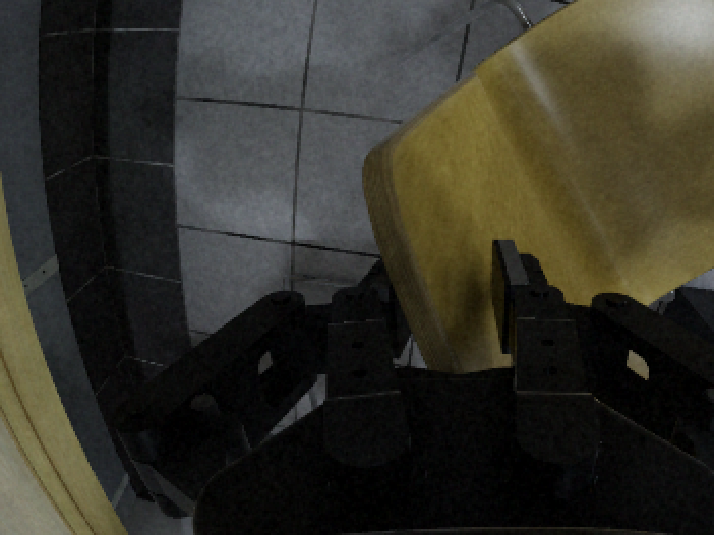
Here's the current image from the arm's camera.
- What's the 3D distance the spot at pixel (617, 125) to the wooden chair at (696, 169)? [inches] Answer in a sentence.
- The straight-line distance between the spot at pixel (617, 125) and the wooden chair at (696, 169) is 4.6 inches.
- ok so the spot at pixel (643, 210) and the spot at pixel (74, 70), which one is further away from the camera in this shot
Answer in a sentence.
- Of the spot at pixel (643, 210) and the spot at pixel (74, 70), the one farther from the camera is the spot at pixel (74, 70).
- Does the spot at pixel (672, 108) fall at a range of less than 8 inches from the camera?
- no
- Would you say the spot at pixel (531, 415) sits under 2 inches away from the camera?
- no
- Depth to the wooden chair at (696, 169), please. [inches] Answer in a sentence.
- By my estimate, the wooden chair at (696, 169) is 16.9 inches from the camera.
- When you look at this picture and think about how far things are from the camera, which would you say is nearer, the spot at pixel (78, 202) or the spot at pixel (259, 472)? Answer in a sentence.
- Weighing the spot at pixel (78, 202) against the spot at pixel (259, 472) for camera distance, the nearer is the spot at pixel (259, 472).
